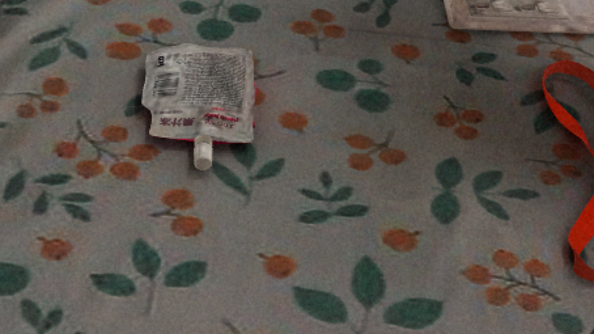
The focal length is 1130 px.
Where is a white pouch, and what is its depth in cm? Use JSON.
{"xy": [220, 101], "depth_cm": 93.6}
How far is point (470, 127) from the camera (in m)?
0.97
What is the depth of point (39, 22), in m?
1.02
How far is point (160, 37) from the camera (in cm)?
103.1
